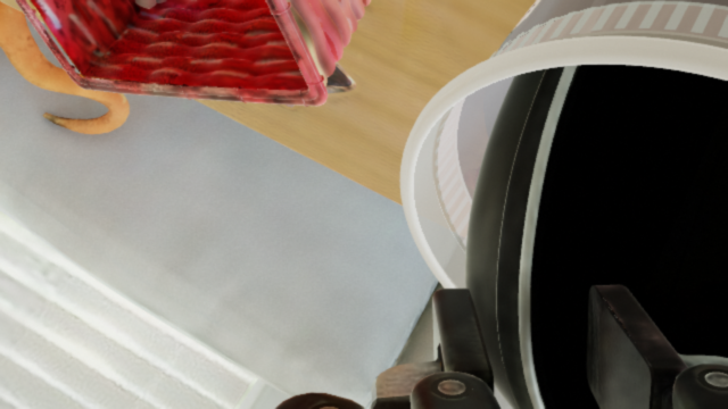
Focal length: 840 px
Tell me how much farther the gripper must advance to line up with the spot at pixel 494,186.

0.021 m

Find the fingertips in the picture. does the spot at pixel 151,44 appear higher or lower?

Higher

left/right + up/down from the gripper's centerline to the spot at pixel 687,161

Right 0.044 m, up 0.025 m

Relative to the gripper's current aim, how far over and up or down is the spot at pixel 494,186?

Left 0.005 m, up 0.024 m

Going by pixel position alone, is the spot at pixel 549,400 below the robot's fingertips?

Yes

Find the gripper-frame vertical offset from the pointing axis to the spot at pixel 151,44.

Up 0.035 m

